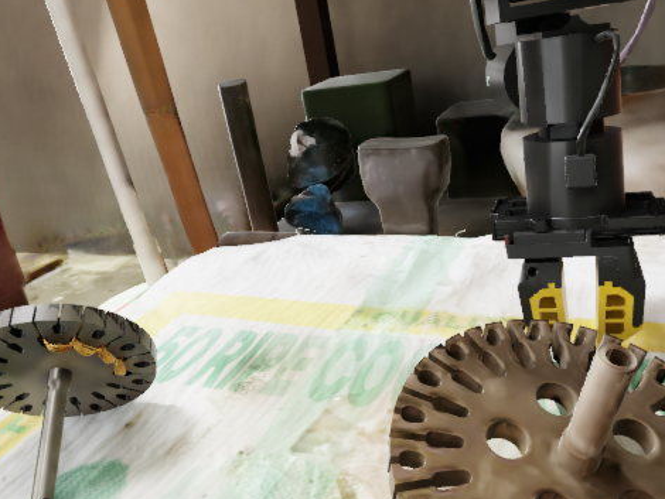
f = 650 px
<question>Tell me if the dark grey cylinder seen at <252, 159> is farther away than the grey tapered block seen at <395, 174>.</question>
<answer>yes</answer>
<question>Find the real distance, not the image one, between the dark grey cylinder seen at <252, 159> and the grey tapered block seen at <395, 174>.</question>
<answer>approx. 9.8 inches</answer>
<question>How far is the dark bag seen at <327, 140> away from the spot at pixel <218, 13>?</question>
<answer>approx. 23.8 inches</answer>
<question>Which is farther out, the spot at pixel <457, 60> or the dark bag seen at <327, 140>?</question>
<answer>the spot at pixel <457, 60></answer>
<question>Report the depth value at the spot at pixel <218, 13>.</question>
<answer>approx. 53.4 inches</answer>
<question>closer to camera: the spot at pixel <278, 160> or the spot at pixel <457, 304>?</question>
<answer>the spot at pixel <457, 304></answer>
